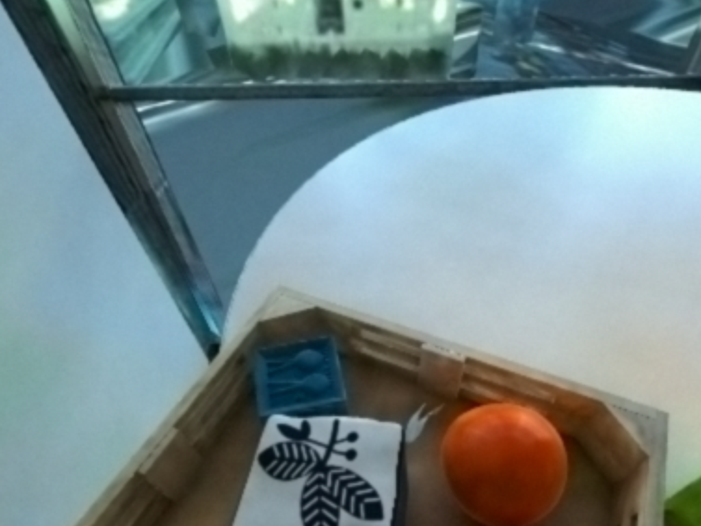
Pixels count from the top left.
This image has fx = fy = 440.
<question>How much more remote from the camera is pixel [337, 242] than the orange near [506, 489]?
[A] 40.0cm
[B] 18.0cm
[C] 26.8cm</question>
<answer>[C]</answer>
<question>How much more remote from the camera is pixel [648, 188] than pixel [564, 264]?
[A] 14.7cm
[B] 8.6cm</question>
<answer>[B]</answer>
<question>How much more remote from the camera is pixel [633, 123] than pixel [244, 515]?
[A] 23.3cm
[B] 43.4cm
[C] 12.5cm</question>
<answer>[B]</answer>
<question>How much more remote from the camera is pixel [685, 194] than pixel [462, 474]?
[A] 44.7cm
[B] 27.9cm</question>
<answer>[B]</answer>
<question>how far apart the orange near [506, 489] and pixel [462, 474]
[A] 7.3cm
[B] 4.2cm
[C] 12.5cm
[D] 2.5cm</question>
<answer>[D]</answer>
